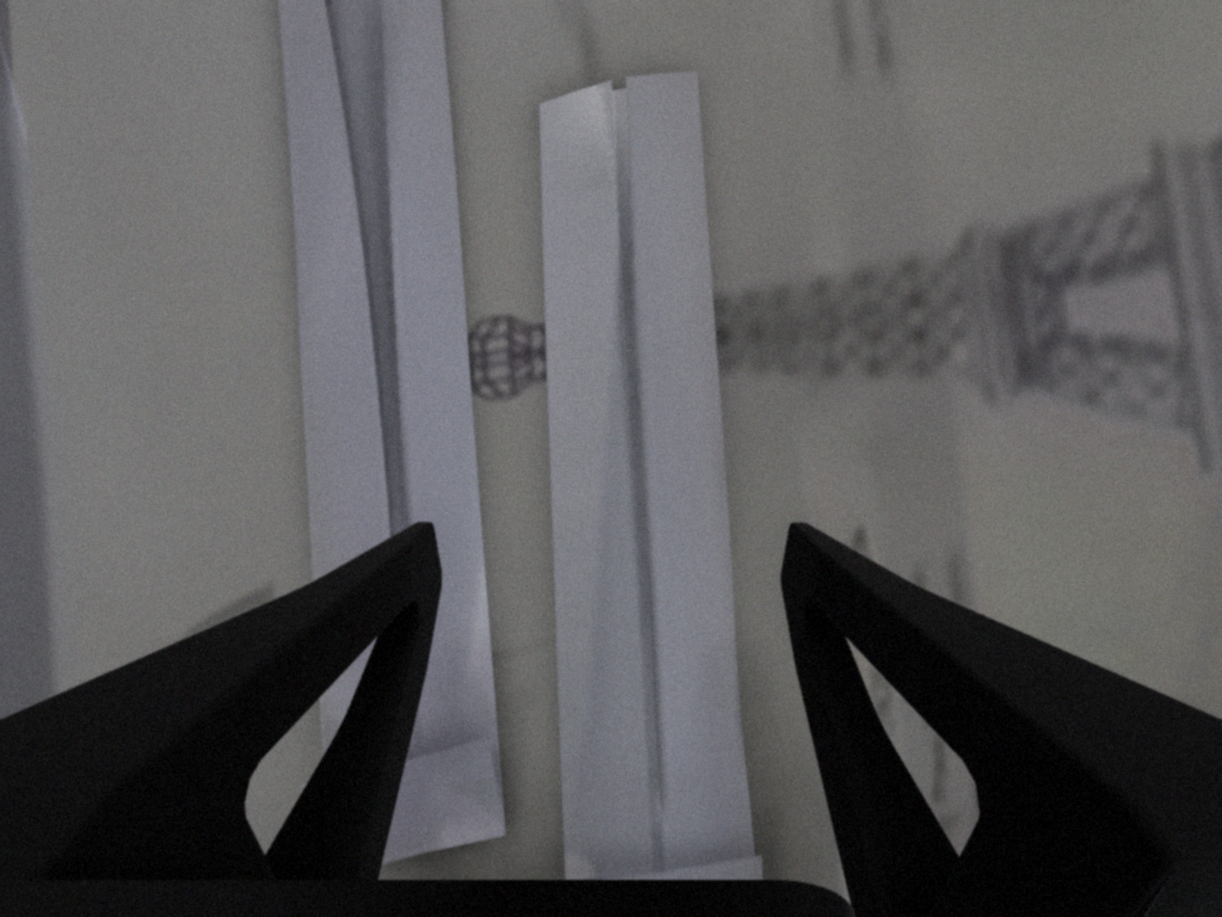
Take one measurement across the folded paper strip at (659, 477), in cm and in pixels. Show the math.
True size ≈ 4.8 cm
Opposite edges: (550, 482), (725, 475)
Size in pixels = √((725 − 550)² + (482 − 475)²) = 175 px
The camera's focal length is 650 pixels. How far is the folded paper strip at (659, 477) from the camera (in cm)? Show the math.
Distance from the camera = focal length × true size ÷ size in pixels = 650 × 4.8 ÷ 175 = 17.8 cm
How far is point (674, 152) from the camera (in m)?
0.181
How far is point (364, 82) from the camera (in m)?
0.183
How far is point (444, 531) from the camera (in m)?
0.175
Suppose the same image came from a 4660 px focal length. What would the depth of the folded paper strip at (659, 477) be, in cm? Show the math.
Distance from the camera = focal length × true size ÷ size in pixels = 4660 × 4.8 ÷ 175 = 127.8 cm
